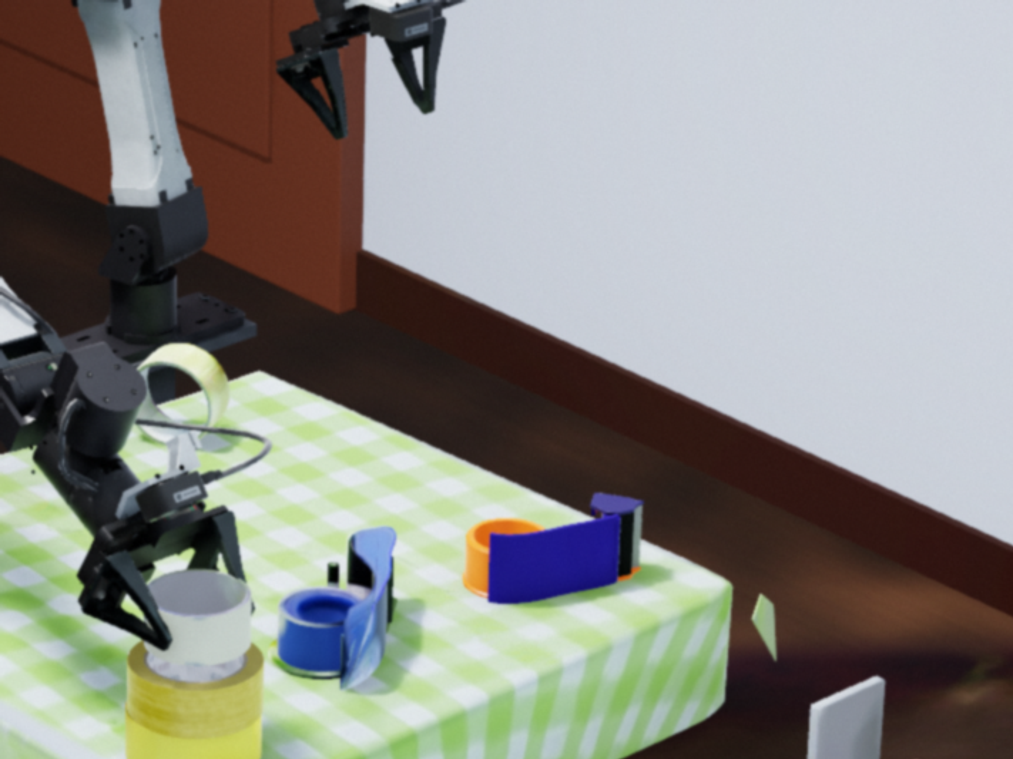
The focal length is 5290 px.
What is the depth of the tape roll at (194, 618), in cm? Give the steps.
Real size ≈ 7.1 cm
Edges: (162, 618), (250, 618)
Size in pixels = 250 − 162 = 88 px
Distance = focal length × real size / size in pixels = 5290 × 7.1 / 88 = 426.8 cm
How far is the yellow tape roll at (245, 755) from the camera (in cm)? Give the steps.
Real size ≈ 10.7 cm
Edges: (125, 741), (260, 754)
Size in pixels = √((260 − 125)² + (754 − 741)²) = 136 px
Distance = focal length × real size / size in pixels = 5290 × 10.7 / 136 = 416.2 cm
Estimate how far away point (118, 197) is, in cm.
482.4
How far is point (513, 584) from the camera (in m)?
4.471
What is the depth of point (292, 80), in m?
4.595
